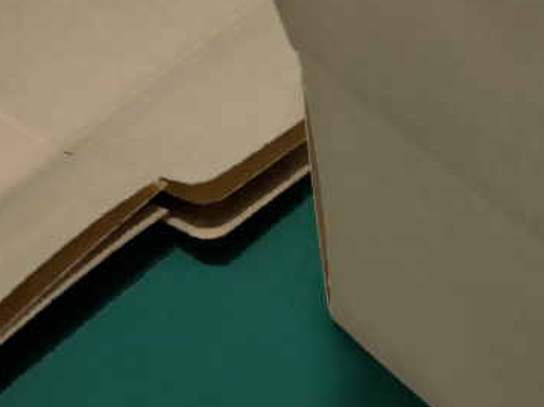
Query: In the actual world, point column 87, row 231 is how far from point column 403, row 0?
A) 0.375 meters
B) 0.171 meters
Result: B
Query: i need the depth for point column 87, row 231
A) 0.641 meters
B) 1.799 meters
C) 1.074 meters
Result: A
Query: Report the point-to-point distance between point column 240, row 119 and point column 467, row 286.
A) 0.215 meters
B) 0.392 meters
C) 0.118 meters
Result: C
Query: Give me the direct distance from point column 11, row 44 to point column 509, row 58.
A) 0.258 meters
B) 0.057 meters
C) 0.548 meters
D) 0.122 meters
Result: A
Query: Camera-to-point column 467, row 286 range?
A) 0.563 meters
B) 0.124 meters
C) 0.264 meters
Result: A
